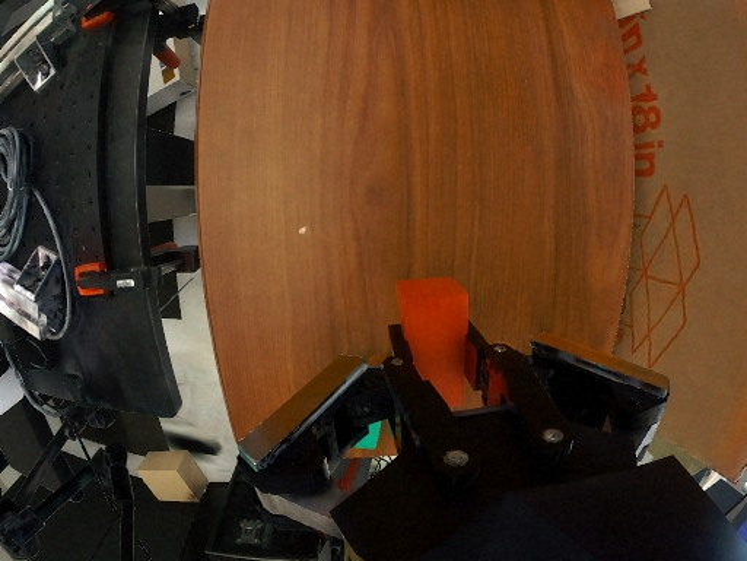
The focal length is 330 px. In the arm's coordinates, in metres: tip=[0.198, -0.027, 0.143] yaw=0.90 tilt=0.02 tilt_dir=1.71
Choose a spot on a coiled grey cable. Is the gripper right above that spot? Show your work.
Coiled grey cable: at (18, 159)
Where the gripper would land: (409, 304)
Gap right in the image: about -0.360 m
Gap up in the image: about 0.165 m
Image right, in the arm's axes = (cos(yaw), sin(yaw)) = (cos(0.90), sin(0.90)) = (0.622, 0.783)
Image up, in the arm's axes = (-sin(yaw), cos(yaw)) = (-0.783, 0.622)
Move = gap right * image right + gap up * image up = -0.360 * (0.622, 0.783) + 0.165 * (-0.783, 0.622) = (-0.353, -0.179) m
Goal = tip + move = (0.198, -0.027) + (-0.353, -0.179) = (-0.155, -0.206) m
Distance to move = sqrt((-0.353)^2 + (-0.179)^2) = 0.396 m
Lined up (within 0.02 m)? 0.396 >= 0.02, so no
